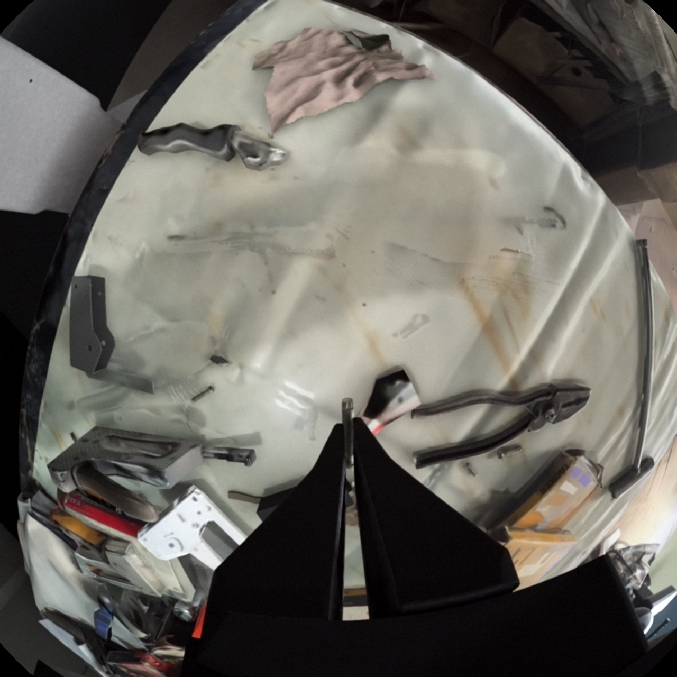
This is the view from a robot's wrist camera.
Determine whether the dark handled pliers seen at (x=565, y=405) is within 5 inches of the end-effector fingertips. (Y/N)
N
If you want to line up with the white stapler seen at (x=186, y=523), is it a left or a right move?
left
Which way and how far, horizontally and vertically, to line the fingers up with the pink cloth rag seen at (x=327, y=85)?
left by 0.4 inches; up by 7.2 inches
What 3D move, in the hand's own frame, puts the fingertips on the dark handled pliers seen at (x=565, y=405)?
right by 9.3 inches; down by 3.9 inches; forward by 4.6 inches
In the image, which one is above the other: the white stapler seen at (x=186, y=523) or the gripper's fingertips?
the gripper's fingertips
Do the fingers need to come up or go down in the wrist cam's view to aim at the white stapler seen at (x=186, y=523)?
down
